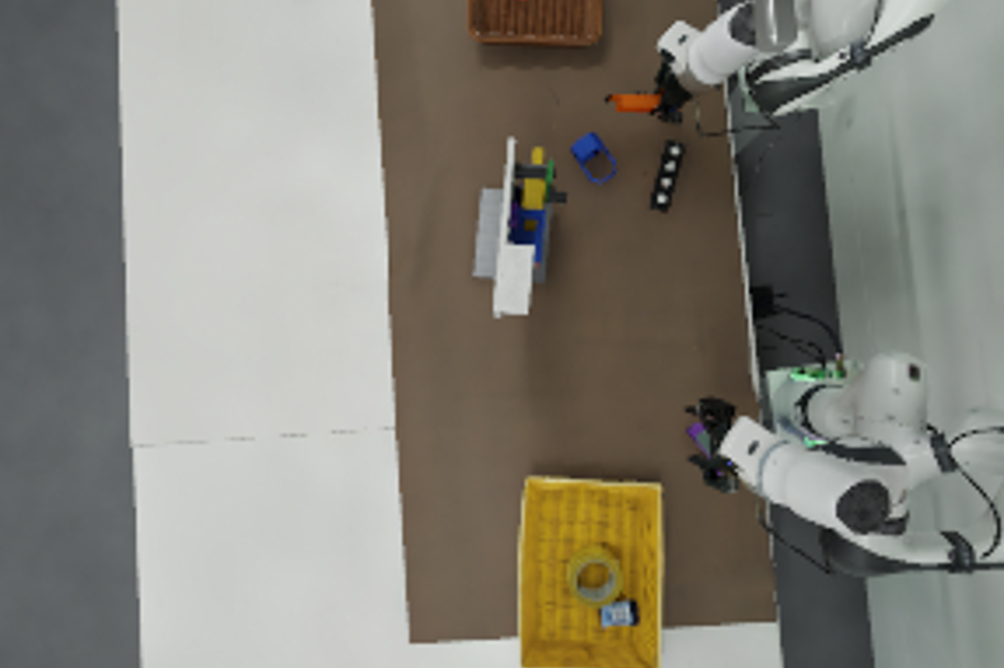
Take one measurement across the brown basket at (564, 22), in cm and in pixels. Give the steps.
True size ≈ 29.7 cm
Opposite edges: (468, 3), (600, 3)
Apparent size = 600 - 468 = 132 px
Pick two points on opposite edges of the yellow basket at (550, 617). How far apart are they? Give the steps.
True size ≈ 29.9 cm
Opposite edges: (518, 574), (660, 579)
Apparent size = sqrt((660 - 518)^2 + (579 - 574)^2) = 142 px
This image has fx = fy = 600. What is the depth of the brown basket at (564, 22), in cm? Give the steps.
Depth = focal length * true size / apparent size = 600 * 29.7 / 132 = 135.0 cm
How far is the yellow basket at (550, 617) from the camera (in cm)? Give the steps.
Depth = focal length * true size / apparent size = 600 * 29.9 / 142 = 126.3 cm
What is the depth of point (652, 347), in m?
1.323
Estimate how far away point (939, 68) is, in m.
1.512
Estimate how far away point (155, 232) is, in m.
1.363
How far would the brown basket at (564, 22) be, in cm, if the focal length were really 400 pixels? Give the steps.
Depth = focal length * true size / apparent size = 400 * 29.7 / 132 = 90.0 cm
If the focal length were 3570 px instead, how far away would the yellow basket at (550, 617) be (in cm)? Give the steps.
Depth = focal length * true size / apparent size = 3570 * 29.9 / 142 = 751.7 cm
